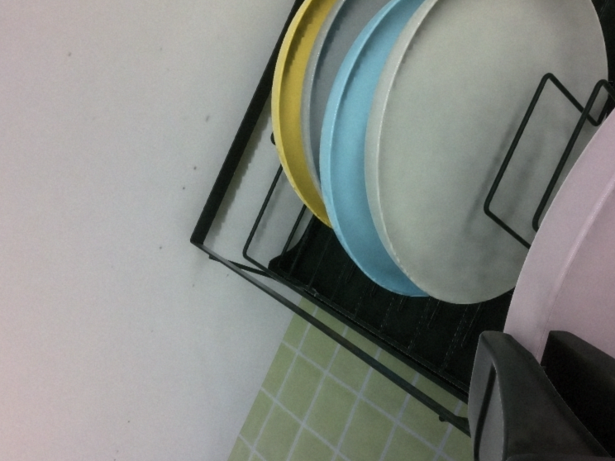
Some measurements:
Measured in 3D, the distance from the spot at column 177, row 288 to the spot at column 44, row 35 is 0.22 m.
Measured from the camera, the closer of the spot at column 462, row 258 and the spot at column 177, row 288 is the spot at column 462, row 258.
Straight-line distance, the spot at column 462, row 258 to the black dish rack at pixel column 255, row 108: 0.20 m.
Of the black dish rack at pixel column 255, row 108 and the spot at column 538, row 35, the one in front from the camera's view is the spot at column 538, row 35.
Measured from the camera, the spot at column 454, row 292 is 0.32 m away.
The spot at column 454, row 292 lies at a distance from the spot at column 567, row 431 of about 0.25 m.
